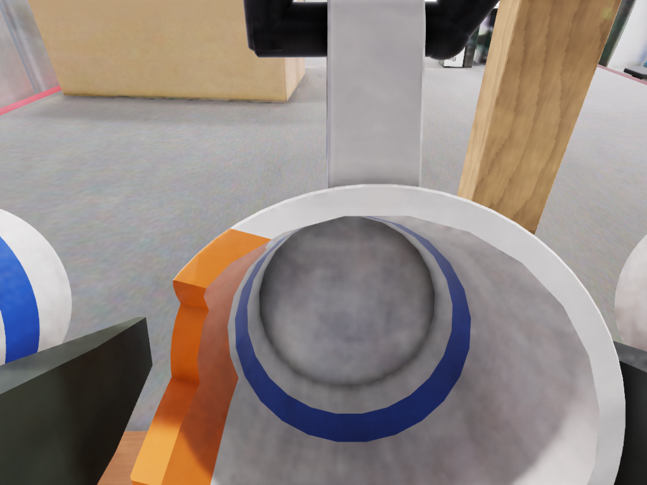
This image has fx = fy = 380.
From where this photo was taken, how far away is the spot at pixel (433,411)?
3.0 inches
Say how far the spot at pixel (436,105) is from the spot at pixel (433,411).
30.6 inches
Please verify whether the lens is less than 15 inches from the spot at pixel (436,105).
no
